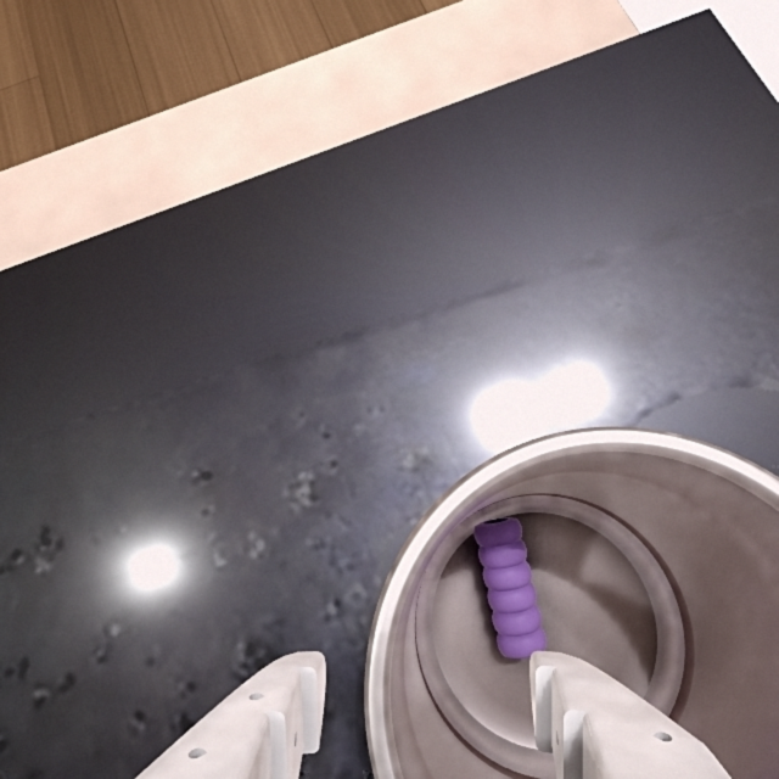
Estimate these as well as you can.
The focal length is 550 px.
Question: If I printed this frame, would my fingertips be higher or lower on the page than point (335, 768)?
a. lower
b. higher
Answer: b

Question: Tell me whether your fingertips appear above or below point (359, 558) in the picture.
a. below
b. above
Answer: a

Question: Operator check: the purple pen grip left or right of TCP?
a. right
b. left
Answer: a

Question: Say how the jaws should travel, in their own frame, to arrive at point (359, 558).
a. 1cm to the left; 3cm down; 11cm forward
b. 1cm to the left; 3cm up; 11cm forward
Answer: a

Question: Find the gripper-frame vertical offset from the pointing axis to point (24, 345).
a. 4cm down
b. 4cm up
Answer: b

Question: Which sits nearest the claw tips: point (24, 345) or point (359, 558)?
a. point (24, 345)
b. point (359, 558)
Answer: b

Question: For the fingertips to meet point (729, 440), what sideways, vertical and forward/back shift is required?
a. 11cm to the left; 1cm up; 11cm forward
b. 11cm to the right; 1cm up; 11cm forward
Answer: b

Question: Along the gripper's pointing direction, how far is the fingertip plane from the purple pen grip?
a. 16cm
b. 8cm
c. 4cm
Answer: b

